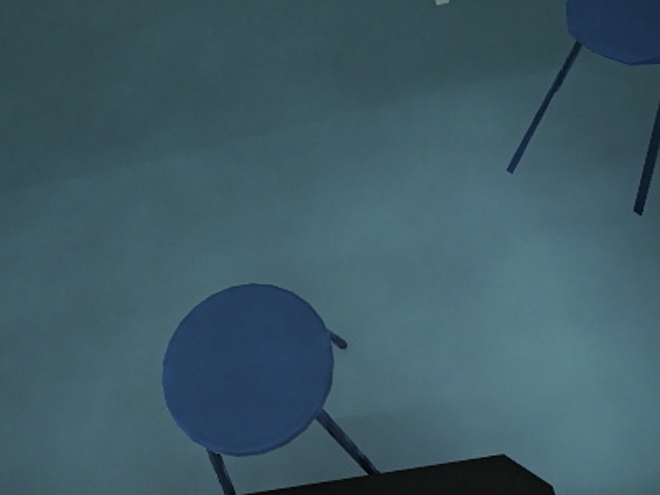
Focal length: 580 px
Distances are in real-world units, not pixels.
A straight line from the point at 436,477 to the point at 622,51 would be 89.5 cm long.
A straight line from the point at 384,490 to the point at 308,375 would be 27.8 cm long.
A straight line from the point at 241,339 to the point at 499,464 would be 50.0 cm long.
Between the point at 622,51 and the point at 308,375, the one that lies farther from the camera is the point at 622,51.
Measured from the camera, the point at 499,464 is 104.4 cm away.
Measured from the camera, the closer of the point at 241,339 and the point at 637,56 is the point at 241,339.
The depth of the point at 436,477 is 104.5 cm.
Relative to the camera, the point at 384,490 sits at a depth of 104.4 cm.
